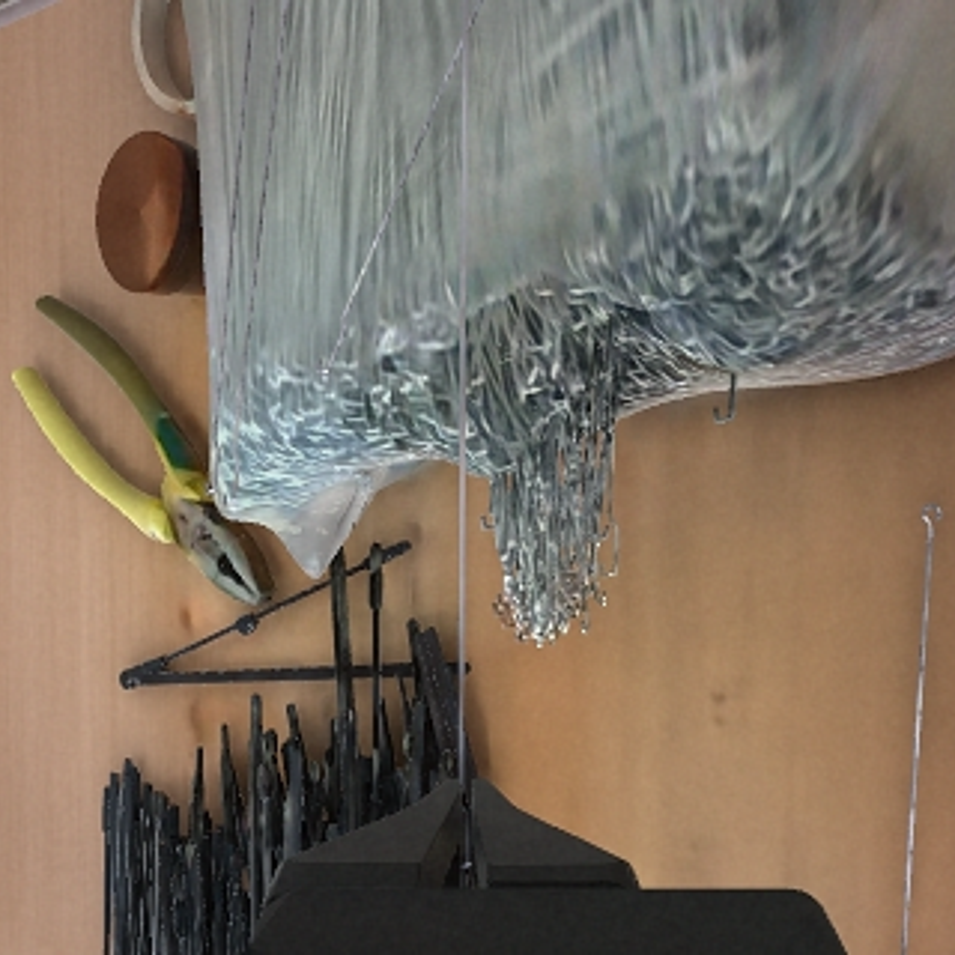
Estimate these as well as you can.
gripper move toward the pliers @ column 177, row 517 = 12.3 cm to the left, 1.0 cm up and 19.9 cm forward
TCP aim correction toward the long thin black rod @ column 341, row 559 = 4.8 cm to the left and 1.0 cm up
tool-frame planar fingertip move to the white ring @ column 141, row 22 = 13.7 cm to the left and 20.7 cm up
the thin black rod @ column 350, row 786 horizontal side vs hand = left
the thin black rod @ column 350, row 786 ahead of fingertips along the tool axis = 10.6 cm
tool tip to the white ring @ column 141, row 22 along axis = 24.1 cm
